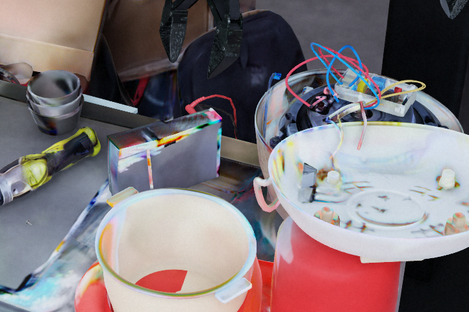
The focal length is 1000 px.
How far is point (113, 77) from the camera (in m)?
1.895
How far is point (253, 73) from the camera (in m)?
2.258
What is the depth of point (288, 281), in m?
1.133
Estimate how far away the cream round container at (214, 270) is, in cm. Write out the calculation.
True size ≈ 18.8 cm
Edge pixels: (96, 252), (256, 252)
Size in pixels = 256 - 96 = 160 px
Distance = focal length · true size / size in pixels = 1000 · 18.8 / 160 = 117.5 cm
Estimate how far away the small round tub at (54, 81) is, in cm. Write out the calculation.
True size ≈ 8.2 cm
Edge pixels: (27, 87), (79, 87)
Size in pixels = 79 - 27 = 52 px
Distance = focal length · true size / size in pixels = 1000 · 8.2 / 52 = 157.7 cm
